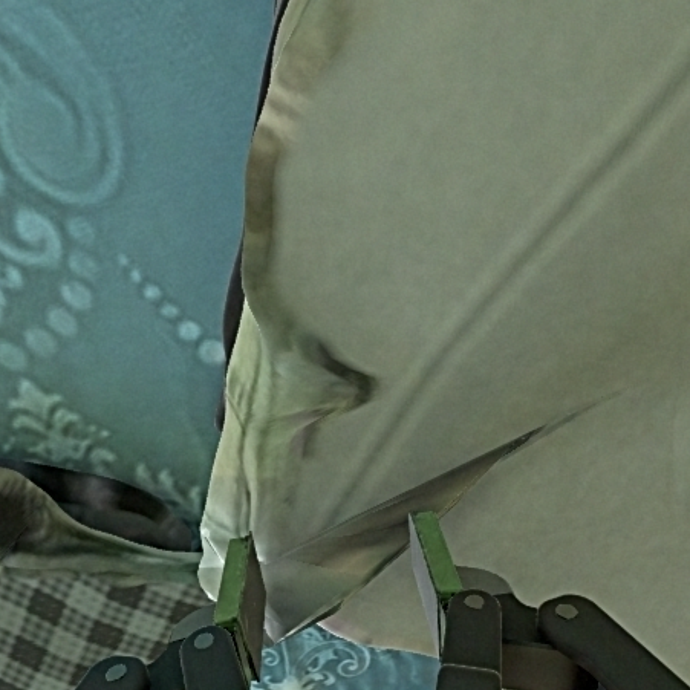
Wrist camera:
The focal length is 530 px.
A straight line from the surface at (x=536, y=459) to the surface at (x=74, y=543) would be 26.5 cm long.
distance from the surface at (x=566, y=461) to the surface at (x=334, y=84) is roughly 13.4 cm
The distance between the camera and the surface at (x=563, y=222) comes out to 15.4 cm.
